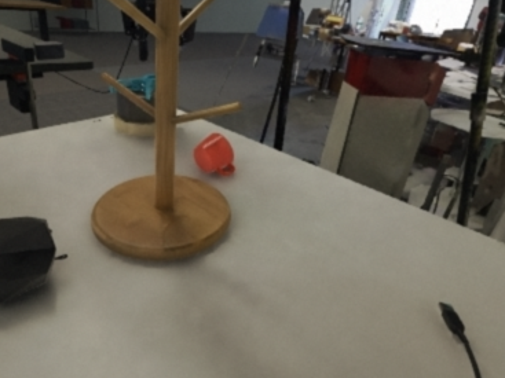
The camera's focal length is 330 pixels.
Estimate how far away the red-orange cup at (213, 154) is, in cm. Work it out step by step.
Physical size ≈ 6.8 cm
Edge pixels: (202, 140), (229, 174)
Size in the image = sqrt((229 - 202)^2 + (174 - 140)^2) = 43 px
Depth = focal length * physical size / size in the image = 330 * 6.8 / 43 = 52.2 cm
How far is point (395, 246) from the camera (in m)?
0.418
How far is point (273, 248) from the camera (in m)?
0.388
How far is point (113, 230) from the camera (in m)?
0.362
